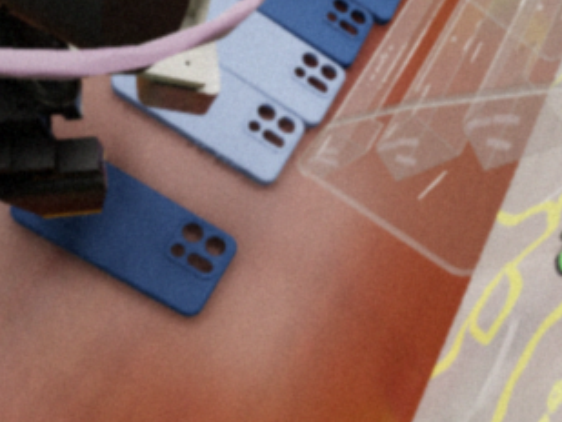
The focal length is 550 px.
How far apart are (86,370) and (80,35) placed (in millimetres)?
249

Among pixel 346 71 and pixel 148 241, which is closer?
pixel 148 241

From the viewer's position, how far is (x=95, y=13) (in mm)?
196

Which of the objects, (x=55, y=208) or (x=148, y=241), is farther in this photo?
(x=148, y=241)

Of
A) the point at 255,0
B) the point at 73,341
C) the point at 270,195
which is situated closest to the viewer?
the point at 255,0

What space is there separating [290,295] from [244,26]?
24.3 cm

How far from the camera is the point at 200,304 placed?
15.91 inches

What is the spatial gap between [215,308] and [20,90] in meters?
0.197

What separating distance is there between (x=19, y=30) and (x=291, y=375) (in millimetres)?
279

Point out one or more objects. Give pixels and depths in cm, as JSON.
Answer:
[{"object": "light blue phone case", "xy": [237, 142], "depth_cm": 46.6}]

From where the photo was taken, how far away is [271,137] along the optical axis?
49.0cm

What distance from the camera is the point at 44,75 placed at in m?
0.143

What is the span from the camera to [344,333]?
1.430 feet

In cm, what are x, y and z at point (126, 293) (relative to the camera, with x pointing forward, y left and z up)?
(40.4, 11.2, -6.3)

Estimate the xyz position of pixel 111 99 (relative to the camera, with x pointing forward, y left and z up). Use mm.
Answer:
(463, 132, 84)

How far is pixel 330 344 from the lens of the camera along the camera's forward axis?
1.407ft

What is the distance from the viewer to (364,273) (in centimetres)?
46.2

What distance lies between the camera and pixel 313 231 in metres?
0.465
